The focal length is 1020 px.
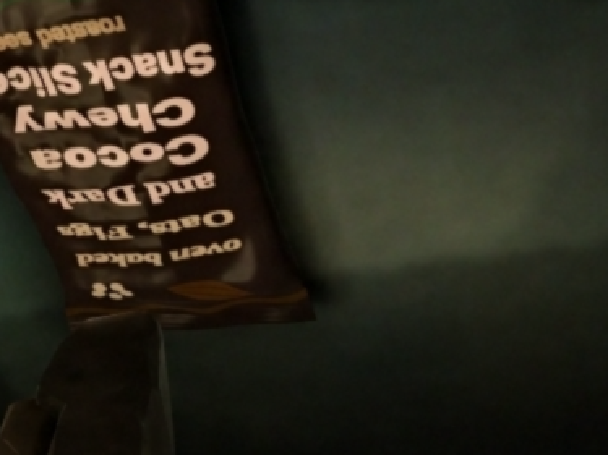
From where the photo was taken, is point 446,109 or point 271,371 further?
point 271,371

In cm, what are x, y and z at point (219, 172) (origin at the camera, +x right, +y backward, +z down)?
(-1.9, -23.0, -1.2)

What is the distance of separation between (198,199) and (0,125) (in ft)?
0.147

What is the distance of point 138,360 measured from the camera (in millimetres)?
113

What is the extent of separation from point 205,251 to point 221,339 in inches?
1.99

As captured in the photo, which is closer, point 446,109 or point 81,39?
point 81,39

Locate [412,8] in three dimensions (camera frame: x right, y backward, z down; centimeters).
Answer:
(2.3, -21.4, -4.6)

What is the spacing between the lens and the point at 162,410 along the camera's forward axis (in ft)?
0.372

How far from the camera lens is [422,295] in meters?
0.275

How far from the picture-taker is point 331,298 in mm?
277

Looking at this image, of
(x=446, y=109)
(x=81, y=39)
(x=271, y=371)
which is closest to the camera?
(x=81, y=39)

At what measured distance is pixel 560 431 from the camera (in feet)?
1.033

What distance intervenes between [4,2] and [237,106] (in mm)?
51

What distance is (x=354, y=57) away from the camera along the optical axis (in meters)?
0.224

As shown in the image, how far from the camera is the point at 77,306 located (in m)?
0.268

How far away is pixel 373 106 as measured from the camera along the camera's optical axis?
9.14 inches

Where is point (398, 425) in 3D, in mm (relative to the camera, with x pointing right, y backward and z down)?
(29, -316, 61)

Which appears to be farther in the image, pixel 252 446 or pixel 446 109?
pixel 252 446

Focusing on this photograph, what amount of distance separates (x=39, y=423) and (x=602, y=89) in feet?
0.523

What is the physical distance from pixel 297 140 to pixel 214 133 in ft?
0.080

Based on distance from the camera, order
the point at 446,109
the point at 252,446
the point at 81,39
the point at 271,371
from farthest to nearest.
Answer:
1. the point at 252,446
2. the point at 271,371
3. the point at 446,109
4. the point at 81,39

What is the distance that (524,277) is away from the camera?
0.268 m

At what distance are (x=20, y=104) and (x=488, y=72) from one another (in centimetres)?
10.1
